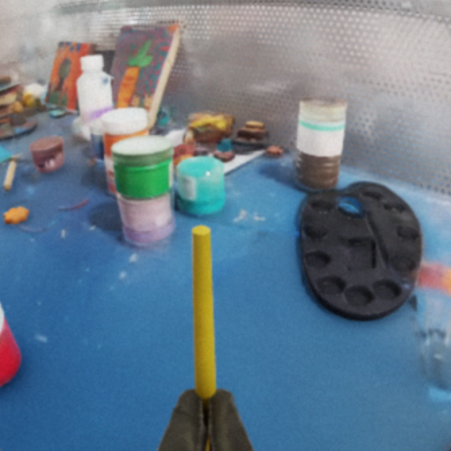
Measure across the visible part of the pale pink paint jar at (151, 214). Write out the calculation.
True span: about 5.8 cm
Endpoints: (121, 218), (174, 212)
Span in pixels = sqrt((174 - 121)^2 + (218 - 212)^2) = 53 px
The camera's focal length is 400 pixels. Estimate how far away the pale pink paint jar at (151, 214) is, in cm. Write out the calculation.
Distance = focal length * true span / span in pixels = 400 * 5.8 / 53 = 43.8 cm
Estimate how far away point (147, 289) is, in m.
0.362
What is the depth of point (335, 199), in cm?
48.7
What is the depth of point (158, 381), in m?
0.267
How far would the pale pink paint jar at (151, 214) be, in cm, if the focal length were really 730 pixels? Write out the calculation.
Distance = focal length * true span / span in pixels = 730 * 5.8 / 53 = 79.9 cm
